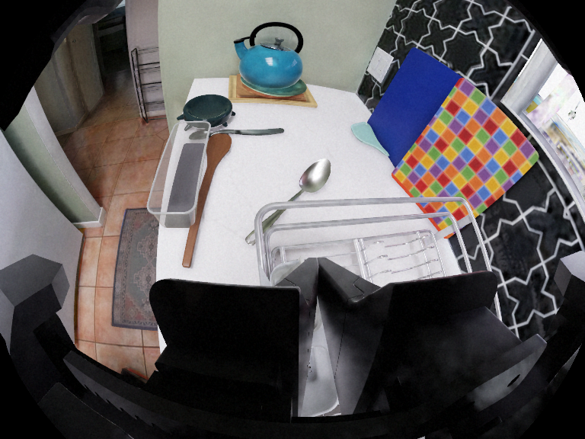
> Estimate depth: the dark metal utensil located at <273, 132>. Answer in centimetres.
50.1 centimeters
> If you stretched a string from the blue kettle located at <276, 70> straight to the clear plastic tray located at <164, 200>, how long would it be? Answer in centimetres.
44.2 centimeters
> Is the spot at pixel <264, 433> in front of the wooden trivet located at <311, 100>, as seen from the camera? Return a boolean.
true
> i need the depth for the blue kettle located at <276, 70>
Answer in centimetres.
49.3 centimeters
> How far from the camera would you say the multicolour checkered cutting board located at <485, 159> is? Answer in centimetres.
30.8 centimeters
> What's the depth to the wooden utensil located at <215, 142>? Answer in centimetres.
43.7 centimeters
